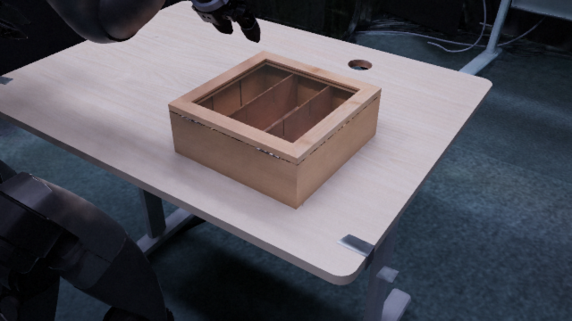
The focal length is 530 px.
[INFO] depth reading for the surface at (139, 251): 0.8 m
[INFO] nearest to cam (the surface at (519, 107)|the surface at (482, 168)): the surface at (482, 168)
[INFO] est. distance the surface at (139, 251) to the surface at (519, 107): 1.8 m
[INFO] depth of the surface at (9, 100): 0.9 m
[INFO] depth at the surface at (189, 231): 1.6 m
[INFO] shallower of the surface at (568, 282) and the surface at (433, 85): the surface at (433, 85)
